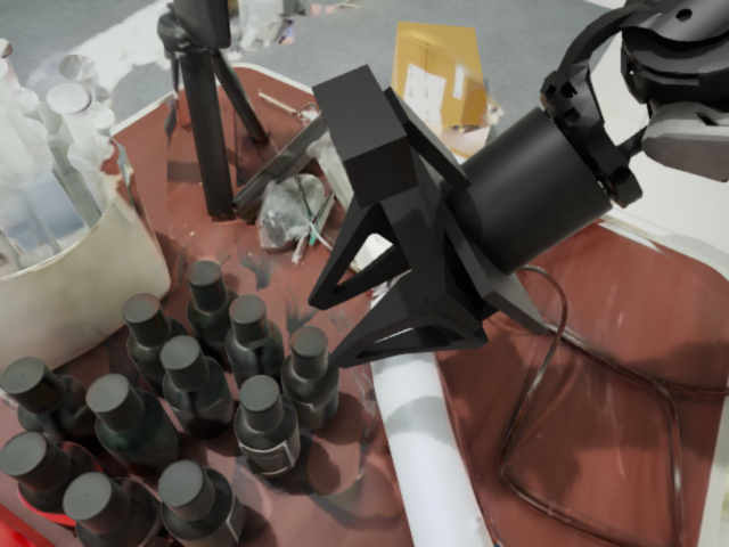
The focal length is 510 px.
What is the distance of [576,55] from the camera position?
19.5cm

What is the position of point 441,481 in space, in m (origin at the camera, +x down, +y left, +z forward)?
(0.115, -0.043, 0.282)

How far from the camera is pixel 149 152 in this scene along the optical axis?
49.5cm

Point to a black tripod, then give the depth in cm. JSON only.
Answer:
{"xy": [189, 24], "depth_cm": 35.3}

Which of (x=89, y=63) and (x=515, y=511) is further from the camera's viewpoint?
(x=515, y=511)

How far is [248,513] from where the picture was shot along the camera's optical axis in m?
0.305

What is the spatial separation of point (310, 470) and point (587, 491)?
0.177 m

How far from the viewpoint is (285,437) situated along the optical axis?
0.280 m

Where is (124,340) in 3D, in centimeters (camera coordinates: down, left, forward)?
(4.8, 17.4, 37.0)

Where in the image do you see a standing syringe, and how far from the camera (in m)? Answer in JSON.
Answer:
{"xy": [99, 157], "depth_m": 0.272}

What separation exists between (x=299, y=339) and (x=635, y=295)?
30.0cm

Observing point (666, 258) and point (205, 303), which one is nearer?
point (205, 303)

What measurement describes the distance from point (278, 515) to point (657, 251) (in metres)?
0.387

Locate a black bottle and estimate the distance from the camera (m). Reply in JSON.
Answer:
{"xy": [197, 377], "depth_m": 0.279}

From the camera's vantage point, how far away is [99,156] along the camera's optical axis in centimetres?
27.1

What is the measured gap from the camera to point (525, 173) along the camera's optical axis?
21.0cm

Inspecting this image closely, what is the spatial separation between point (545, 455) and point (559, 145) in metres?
0.222

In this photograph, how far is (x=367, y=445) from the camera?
1.096 ft

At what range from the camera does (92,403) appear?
0.251m

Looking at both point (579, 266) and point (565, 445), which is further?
point (579, 266)
